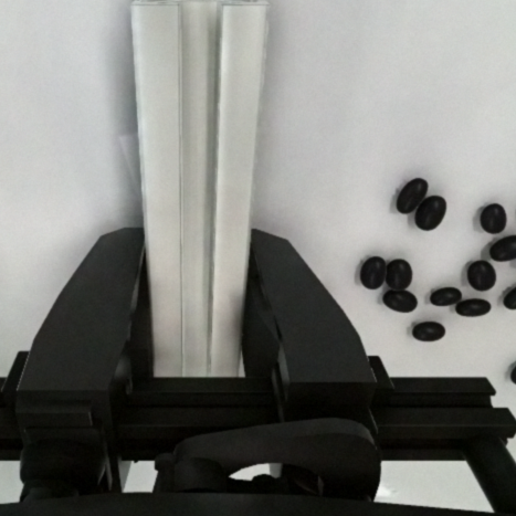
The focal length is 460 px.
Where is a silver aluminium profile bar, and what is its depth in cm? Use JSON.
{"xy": [190, 275], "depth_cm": 9.8}
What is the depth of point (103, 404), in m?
0.066
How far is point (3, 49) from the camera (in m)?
0.091
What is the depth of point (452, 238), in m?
0.115
